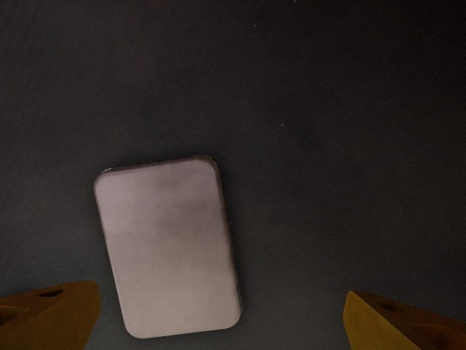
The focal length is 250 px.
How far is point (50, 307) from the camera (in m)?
0.066
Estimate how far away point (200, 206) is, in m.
0.116
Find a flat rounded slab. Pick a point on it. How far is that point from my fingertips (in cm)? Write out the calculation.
Where the fingertips would meet: at (219, 297), depth: about 8.7 cm
Flat rounded slab: at (191, 285), depth: about 12.2 cm
Forward = object depth - fingertip depth = 12.2 - 8.7 = 3.5 cm
Right of the fingertips: about -1.6 cm
Down from the fingertips: about 1.1 cm
Total distance = sqrt(forward^2 + right^2 + down^2) = sqrt(3.5^2 + (-1.6)^2 + 1.1^2) = 4.0 cm
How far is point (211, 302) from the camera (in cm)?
12.3
